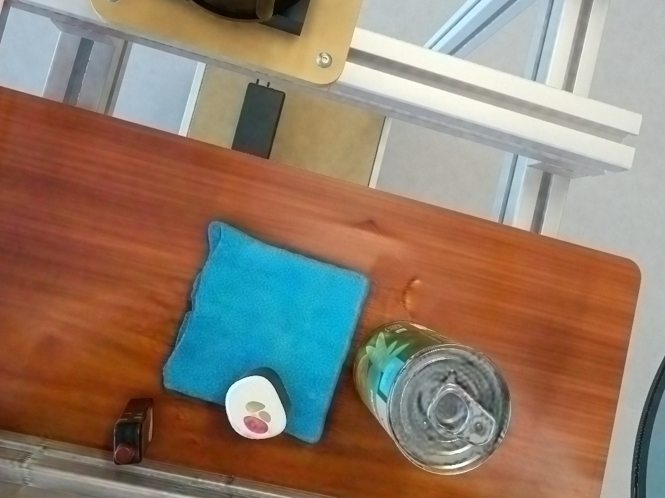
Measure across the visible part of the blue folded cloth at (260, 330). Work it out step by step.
True span: about 10.3 cm
Edges: (192, 308), (345, 358)
Span in the image = sqrt((345 - 192)^2 + (358 - 308)^2) = 161 px
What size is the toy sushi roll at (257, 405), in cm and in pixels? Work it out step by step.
True span: about 3.9 cm
Edges: (244, 374), (271, 437)
Span in the image = sqrt((271 - 244)^2 + (437 - 374)^2) = 69 px
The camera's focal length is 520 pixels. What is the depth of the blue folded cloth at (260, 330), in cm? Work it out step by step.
Distance from the camera = focal length * true span / span in the image = 520 * 10.3 / 161 = 33.3 cm
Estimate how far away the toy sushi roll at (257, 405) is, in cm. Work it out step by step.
Distance from the camera = focal length * true span / span in the image = 520 * 3.9 / 69 = 29.4 cm
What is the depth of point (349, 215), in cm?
34.8
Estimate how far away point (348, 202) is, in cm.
34.8
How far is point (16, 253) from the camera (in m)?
0.322
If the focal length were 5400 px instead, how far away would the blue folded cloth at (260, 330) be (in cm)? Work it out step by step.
Distance from the camera = focal length * true span / span in the image = 5400 * 10.3 / 161 = 345.5 cm
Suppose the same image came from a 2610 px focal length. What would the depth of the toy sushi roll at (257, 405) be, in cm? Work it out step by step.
Distance from the camera = focal length * true span / span in the image = 2610 * 3.9 / 69 = 147.5 cm
